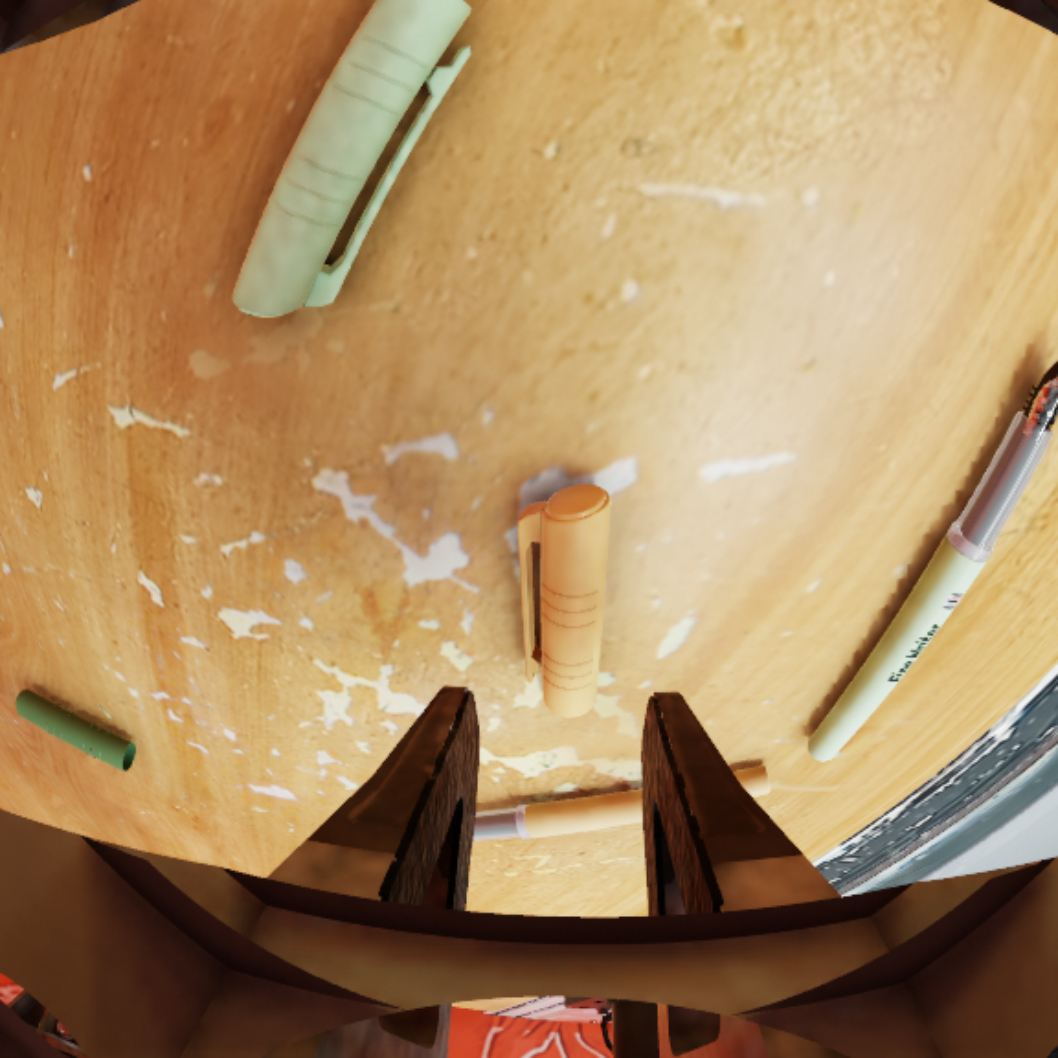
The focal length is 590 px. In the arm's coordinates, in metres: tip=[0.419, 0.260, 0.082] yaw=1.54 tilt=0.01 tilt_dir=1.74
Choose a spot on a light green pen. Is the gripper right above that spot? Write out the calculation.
Light green pen: pixel (1018, 461)
Where the gripper would land: (563, 635)
Gap right in the image ~ 0.093 m
Gap up in the image ~ 0.043 m
Image right, in the arm's axes = (cos(yaw), sin(yaw)) = (cos(1.54), sin(1.54)) = (0.031, 1.000)
Image up, in the arm's axes = (-sin(yaw), cos(yaw)) = (-1.000, 0.031)
Move = gap right * image right + gap up * image up = 0.093 * (0.031, 1.000) + 0.043 * (-1.000, 0.031) = (-0.040, 0.094) m
Goal = tip + move = (0.419, 0.260) + (-0.040, 0.094) = (0.379, 0.354) m
Length of the move = sqrt((-0.040)**2 + 0.094**2) = 0.102 m
Lined up (within 0.02 m)? 0.102 >= 0.02, so no
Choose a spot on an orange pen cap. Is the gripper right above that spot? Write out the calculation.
Orange pen cap: pixel (566, 551)
Where the gripper would land: (563, 635)
Gap right in the image ~ 0.000 m
Gap up in the image ~ 0.021 m
Image right, in the arm's axes = (cos(yaw), sin(yaw)) = (cos(1.54), sin(1.54)) = (0.031, 1.000)
Image up, in the arm's axes = (-sin(yaw), cos(yaw)) = (-1.000, 0.031)
Move = gap right * image right + gap up * image up = 0.000 * (0.031, 1.000) + 0.021 * (-1.000, 0.031) = (-0.021, 0.001) m
Goal = tip + move = (0.419, 0.260) + (-0.021, 0.001) = (0.398, 0.261) m
Length of the move = sqrt((-0.021)**2 + 0.001**2) = 0.021 m
Lined up (within 0.02 m)? 0.021 >= 0.02, so no
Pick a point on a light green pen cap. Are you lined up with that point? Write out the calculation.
Light green pen cap: pixel (370, 85)
Where the gripper would land: (563, 635)
Gap right in the image ~ -0.027 m
Gap up in the image ~ 0.099 m
Image right, in the arm's axes = (cos(yaw), sin(yaw)) = (cos(1.54), sin(1.54)) = (0.031, 1.000)
Image up, in the arm's axes = (-sin(yaw), cos(yaw)) = (-1.000, 0.031)
Move = gap right * image right + gap up * image up = -0.027 * (0.031, 1.000) + 0.099 * (-1.000, 0.031) = (-0.100, -0.024) m
Goal = tip + move = (0.419, 0.260) + (-0.100, -0.024) = (0.319, 0.236) m
Length of the move = sqrt((-0.100)**2 + (-0.024)**2) = 0.103 m
Lined up (within 0.02 m)? 0.103 >= 0.02, so no
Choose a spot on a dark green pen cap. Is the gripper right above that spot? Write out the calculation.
Dark green pen cap: pixel (109, 741)
Where the gripper would land: (563, 635)
Gap right in the image ~ -0.175 m
Gap up in the image ~ -0.080 m
Image right, in the arm's axes = (cos(yaw), sin(yaw)) = (cos(1.54), sin(1.54)) = (0.031, 1.000)
Image up, in the arm's axes = (-sin(yaw), cos(yaw)) = (-1.000, 0.031)
Move = gap right * image right + gap up * image up = -0.175 * (0.031, 1.000) + (-0.080) * (-1.000, 0.031) = (0.075, -0.177) m
Goal = tip + move = (0.419, 0.260) + (0.075, -0.177) = (0.494, 0.083) m
Length of the move = sqrt(0.075**2 + (-0.177)**2) = 0.192 m
Lined up (within 0.02 m)? 0.192 >= 0.02, so no
